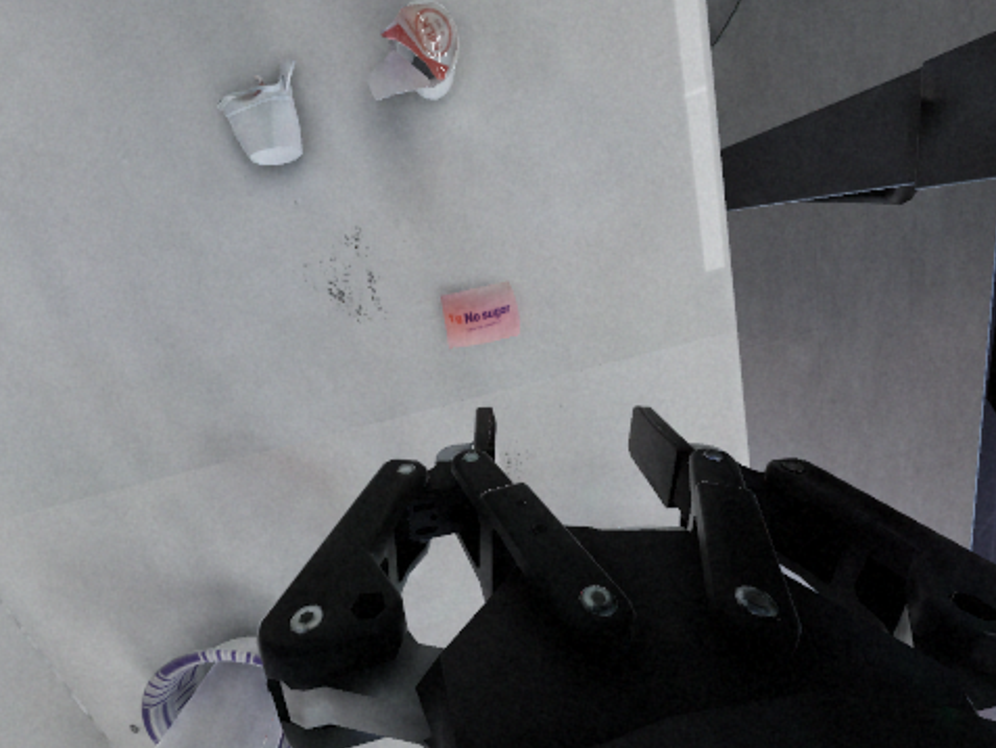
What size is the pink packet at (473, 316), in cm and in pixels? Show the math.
Physical size: about 4.7 cm
Edge pixels: (444, 323), (517, 307)
Apparent size = sqrt((517 - 444)^2 + (323 - 307)^2) = 75 px
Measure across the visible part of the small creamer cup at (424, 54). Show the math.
Physical size: about 3.1 cm
Edge pixels: (390, 46), (454, 62)
Apparent size = sqrt((454 - 390)^2 + (62 - 46)^2) = 66 px
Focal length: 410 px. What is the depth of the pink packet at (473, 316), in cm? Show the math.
Distance = focal length * physical size / apparent size = 410 * 4.7 / 75 = 25.7 cm
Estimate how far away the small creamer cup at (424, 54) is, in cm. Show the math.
Distance = focal length * physical size / apparent size = 410 * 3.1 / 66 = 19.3 cm
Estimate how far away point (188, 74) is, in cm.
22.1
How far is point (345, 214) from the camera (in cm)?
24.1
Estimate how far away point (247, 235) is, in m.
0.245
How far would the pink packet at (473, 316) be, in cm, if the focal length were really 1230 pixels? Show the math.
Distance = focal length * physical size / apparent size = 1230 * 4.7 / 75 = 77.1 cm
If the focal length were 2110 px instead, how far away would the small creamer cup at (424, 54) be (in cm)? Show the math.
Distance = focal length * physical size / apparent size = 2110 * 3.1 / 66 = 99.1 cm
